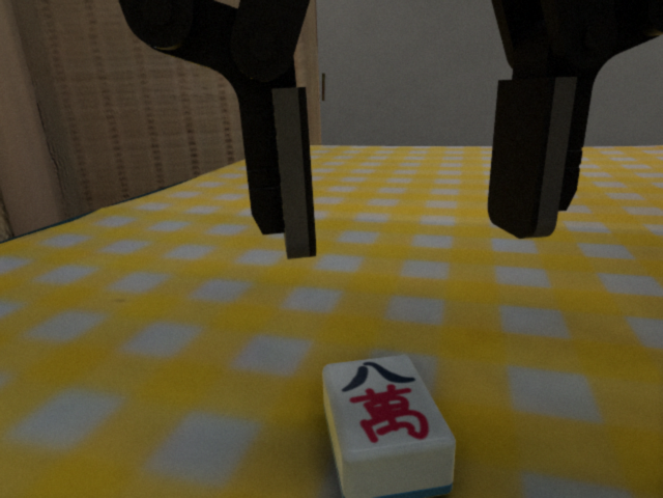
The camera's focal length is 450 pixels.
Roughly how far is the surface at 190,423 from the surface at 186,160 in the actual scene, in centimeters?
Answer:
75.4
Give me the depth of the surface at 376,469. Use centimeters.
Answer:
11.7
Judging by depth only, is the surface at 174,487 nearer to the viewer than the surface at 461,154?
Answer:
yes
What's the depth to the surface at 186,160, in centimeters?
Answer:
84.0
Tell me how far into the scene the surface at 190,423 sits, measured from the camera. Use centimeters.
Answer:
15.5
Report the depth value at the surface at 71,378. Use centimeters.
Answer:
18.3
